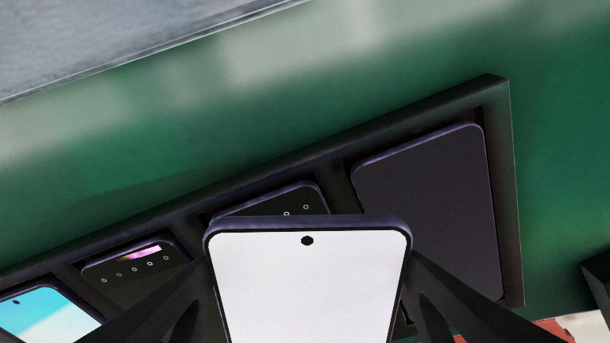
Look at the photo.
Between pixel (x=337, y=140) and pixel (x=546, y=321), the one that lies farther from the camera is pixel (x=546, y=321).
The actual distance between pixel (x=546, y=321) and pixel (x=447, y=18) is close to 1.60 meters.
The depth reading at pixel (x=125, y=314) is 0.07 meters.
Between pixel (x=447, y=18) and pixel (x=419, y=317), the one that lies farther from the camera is pixel (x=447, y=18).
